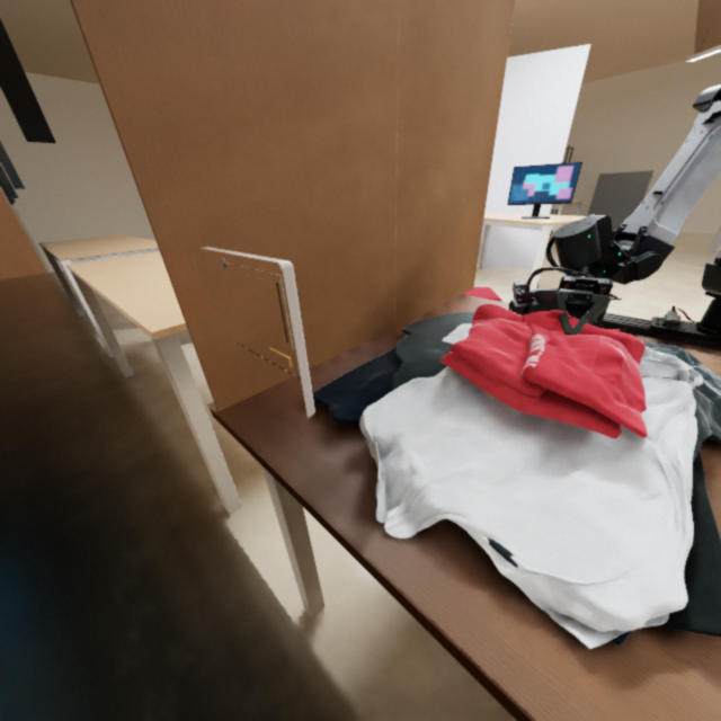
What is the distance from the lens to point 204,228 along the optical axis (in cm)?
37.7

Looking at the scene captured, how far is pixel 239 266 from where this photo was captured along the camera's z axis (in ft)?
1.386

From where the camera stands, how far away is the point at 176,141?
330 mm

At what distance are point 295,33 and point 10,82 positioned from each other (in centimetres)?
42.6

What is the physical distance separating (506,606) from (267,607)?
2.929ft

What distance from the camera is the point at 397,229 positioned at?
62.4 centimetres

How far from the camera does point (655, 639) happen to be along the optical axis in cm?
21.8

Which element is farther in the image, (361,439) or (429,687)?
(429,687)

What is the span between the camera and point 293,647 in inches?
30.58

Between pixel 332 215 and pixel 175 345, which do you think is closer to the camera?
pixel 332 215

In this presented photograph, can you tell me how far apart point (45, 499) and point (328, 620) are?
1.269 meters

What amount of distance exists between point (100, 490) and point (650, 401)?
1763 millimetres

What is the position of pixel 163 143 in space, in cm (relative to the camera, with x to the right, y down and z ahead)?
(-21.6, -23.8, 32.4)

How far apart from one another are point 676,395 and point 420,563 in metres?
0.393

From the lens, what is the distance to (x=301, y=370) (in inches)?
9.11

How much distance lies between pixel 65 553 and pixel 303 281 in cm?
131.9

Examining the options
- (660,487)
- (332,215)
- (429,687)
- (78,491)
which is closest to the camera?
(660,487)

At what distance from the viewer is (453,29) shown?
563 millimetres

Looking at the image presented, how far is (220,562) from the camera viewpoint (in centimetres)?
96.6

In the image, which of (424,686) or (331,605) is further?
(331,605)

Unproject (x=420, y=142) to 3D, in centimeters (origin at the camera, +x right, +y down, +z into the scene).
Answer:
(12.2, -44.0, 59.4)

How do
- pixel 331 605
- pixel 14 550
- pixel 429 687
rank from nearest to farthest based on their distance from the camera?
1. pixel 429 687
2. pixel 331 605
3. pixel 14 550

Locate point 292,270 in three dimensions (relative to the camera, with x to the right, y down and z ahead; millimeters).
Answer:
(-46, -60, 198)
